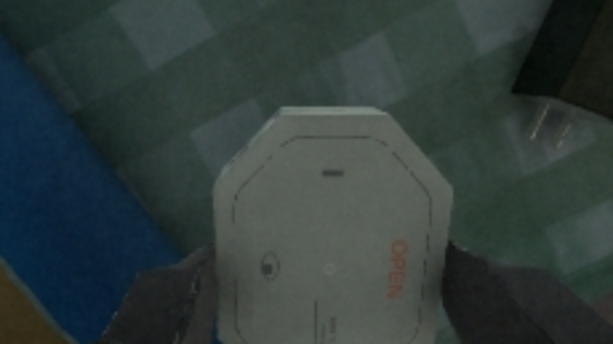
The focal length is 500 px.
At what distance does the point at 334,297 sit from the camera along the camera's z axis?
0.373ft

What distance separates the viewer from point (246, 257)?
0.363 feet

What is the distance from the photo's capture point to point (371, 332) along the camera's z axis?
116 millimetres

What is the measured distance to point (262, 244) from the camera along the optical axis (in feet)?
0.362

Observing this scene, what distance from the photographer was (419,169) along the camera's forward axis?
109 mm

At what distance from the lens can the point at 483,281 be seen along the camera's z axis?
93 mm

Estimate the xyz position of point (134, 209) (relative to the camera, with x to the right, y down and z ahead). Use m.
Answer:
(-0.081, 0.019, 0.226)

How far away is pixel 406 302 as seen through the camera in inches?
4.53

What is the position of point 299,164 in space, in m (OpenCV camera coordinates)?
(-0.002, -0.001, 0.107)

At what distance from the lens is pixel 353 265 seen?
0.112 metres
